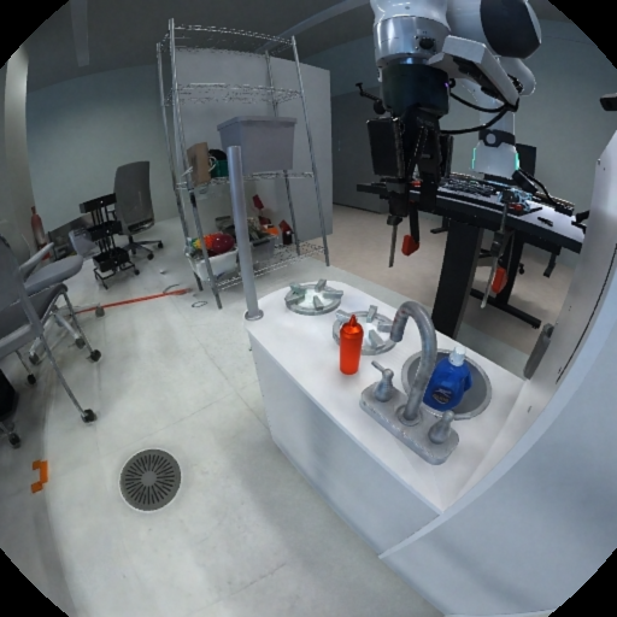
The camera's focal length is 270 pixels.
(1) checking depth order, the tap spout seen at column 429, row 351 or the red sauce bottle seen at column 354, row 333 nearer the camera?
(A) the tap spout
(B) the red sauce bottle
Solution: (A) the tap spout
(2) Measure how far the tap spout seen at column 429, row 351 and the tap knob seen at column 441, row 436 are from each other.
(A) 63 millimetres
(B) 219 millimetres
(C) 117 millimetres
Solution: (C) 117 millimetres
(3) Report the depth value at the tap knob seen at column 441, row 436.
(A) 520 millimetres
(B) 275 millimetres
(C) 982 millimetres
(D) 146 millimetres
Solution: (B) 275 millimetres
